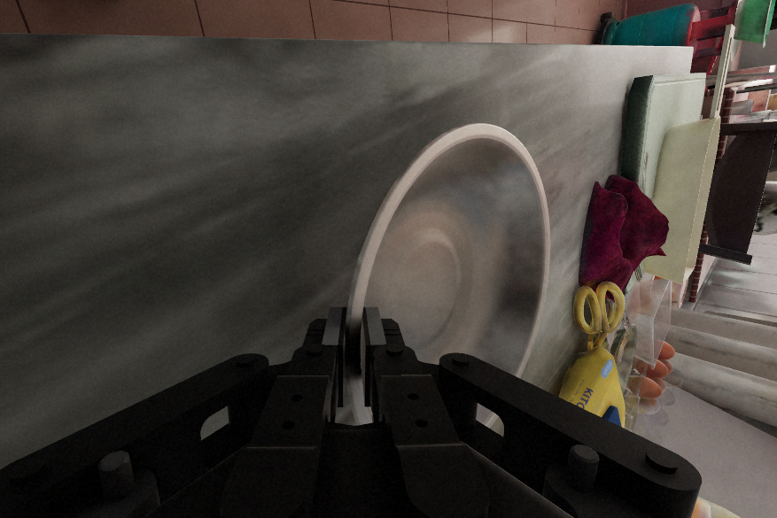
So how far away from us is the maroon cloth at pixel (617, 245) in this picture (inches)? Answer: 18.3 inches
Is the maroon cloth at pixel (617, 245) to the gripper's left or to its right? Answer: right
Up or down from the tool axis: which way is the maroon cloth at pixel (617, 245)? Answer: down
